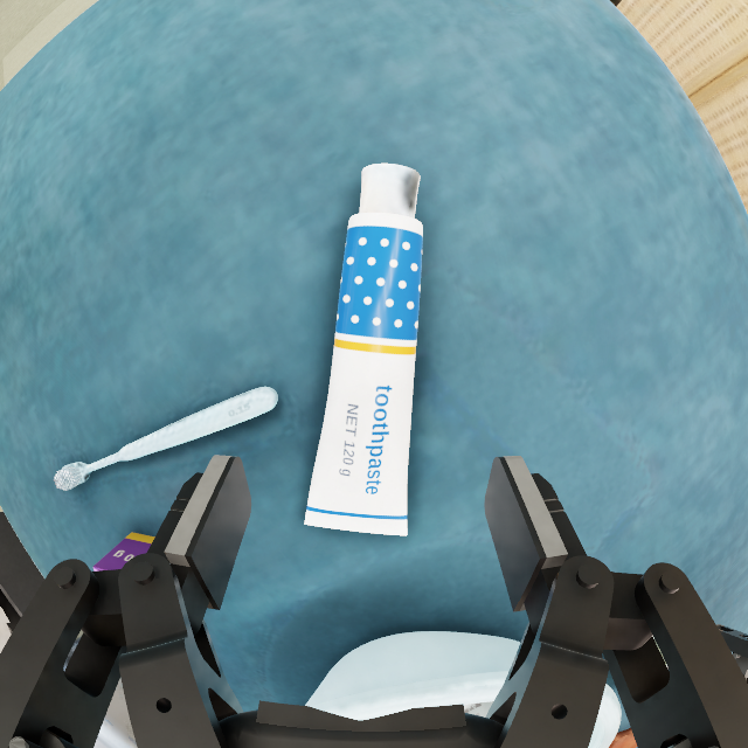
**Going 100 mm along the direction the fingers point: short of the light blue toothbrush still?**
No

**How far does the light blue toothbrush sit to either side of the jaws?**
Left: 128 mm

**Is point (36,436) on the left or right of the gripper as seen in the photo?**
Left

**Find the left/right offset of point (487,69) relative to the tips of the gripper.**
Right: 75 mm

